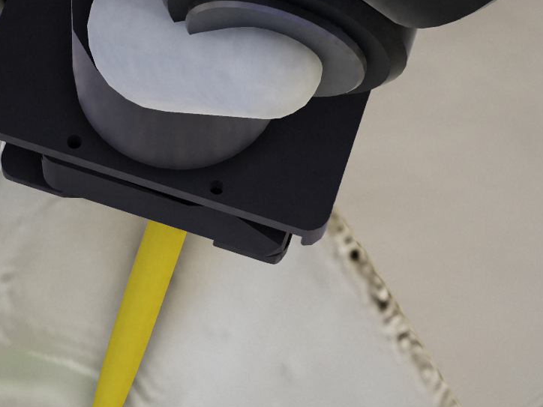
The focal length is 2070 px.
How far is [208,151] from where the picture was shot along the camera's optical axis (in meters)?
0.543

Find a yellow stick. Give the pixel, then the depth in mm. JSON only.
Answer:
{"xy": [120, 360], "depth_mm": 647}

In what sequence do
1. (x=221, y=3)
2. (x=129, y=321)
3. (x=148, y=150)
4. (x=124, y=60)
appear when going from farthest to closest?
(x=129, y=321) > (x=148, y=150) > (x=124, y=60) > (x=221, y=3)

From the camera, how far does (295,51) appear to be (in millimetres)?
449

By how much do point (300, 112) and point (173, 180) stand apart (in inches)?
1.56

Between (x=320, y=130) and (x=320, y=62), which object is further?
(x=320, y=130)

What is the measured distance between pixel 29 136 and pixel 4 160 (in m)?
0.030

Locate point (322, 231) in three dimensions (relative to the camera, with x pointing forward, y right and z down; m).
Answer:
(0.556, 0.014, 0.007)

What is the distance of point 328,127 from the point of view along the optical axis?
55.9 centimetres

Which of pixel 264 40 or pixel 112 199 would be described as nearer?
pixel 264 40

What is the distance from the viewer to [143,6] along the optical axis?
48.3 cm

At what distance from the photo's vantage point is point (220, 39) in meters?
0.455

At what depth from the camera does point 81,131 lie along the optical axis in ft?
1.818

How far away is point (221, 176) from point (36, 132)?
5.1 cm

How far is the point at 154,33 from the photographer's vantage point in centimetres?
47.6

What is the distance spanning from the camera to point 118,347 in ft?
2.126

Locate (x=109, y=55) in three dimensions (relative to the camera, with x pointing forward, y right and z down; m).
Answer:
(0.495, -0.039, -0.035)

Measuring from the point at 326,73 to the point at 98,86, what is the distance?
8.3 cm
